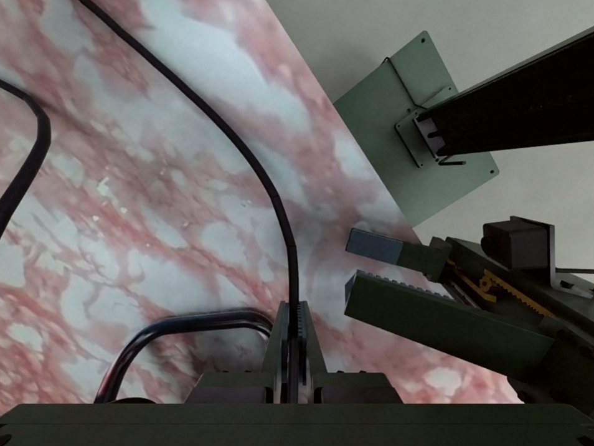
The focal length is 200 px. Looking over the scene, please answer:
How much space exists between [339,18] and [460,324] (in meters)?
1.083

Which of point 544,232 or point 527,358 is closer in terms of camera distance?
point 527,358

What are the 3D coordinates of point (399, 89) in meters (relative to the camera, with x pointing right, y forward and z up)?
(0.315, 0.614, 0.418)

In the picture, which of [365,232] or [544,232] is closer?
[544,232]

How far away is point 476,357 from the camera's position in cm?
9.3

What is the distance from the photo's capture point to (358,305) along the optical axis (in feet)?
0.339

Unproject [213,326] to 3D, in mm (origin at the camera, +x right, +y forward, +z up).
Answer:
(-97, 229, -117)

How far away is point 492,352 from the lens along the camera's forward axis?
9.1 cm

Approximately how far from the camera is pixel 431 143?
1.975 ft

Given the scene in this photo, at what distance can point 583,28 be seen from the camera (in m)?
0.752

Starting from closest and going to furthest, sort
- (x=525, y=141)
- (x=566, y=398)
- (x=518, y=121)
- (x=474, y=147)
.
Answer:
1. (x=566, y=398)
2. (x=525, y=141)
3. (x=518, y=121)
4. (x=474, y=147)

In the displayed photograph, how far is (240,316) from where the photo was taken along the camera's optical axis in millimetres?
230

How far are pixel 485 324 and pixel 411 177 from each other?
0.697 m

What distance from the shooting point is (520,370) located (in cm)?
8.9

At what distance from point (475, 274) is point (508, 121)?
0.458 metres

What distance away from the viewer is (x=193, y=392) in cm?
6.2

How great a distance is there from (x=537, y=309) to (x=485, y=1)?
1.230 m

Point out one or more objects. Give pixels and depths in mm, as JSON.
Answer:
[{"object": "black cable", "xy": [170, 75], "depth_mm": 161}]
